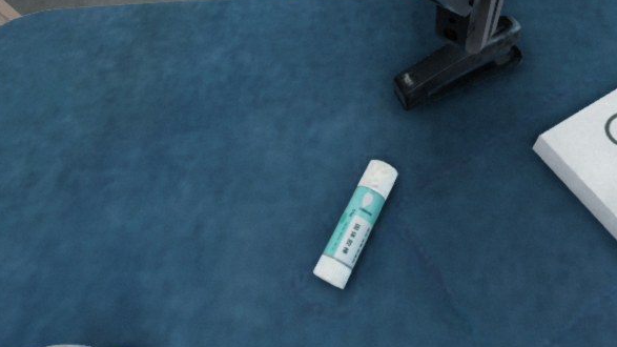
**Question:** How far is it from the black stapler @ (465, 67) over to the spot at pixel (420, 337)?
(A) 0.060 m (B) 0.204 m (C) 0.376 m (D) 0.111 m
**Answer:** B

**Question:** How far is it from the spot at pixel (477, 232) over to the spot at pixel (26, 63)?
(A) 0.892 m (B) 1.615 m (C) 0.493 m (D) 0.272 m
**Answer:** C

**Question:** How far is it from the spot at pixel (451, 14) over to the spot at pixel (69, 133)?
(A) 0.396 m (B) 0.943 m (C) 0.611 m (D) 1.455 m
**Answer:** A

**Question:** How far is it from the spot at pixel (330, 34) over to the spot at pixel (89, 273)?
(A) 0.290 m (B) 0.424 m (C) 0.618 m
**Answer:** A

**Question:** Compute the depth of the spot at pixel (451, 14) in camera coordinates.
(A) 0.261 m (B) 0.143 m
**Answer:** B

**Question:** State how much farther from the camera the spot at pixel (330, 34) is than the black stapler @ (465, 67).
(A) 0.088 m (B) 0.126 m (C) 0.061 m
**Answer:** A

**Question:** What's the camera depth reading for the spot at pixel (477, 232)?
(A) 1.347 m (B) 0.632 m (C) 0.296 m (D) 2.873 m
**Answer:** C

